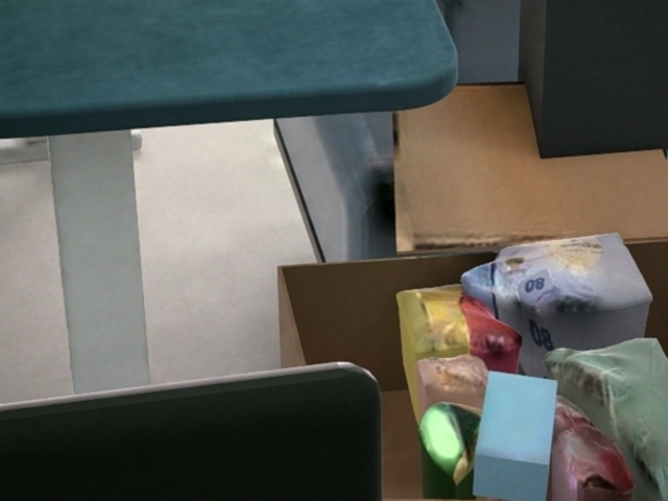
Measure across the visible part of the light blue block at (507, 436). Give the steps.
Real span: about 6.8 cm
Edge pixels: (479, 433), (551, 441)
Apparent span = sqrt((551 - 479)^2 + (441 - 433)^2) = 72 px
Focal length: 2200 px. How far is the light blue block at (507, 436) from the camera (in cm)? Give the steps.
Distance = focal length * real span / apparent span = 2200 * 6.8 / 72 = 207.8 cm
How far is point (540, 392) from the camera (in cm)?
207.6
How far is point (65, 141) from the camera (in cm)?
212.2
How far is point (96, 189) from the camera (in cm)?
215.7
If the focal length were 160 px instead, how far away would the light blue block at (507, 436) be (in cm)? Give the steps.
Distance = focal length * real span / apparent span = 160 * 6.8 / 72 = 15.1 cm
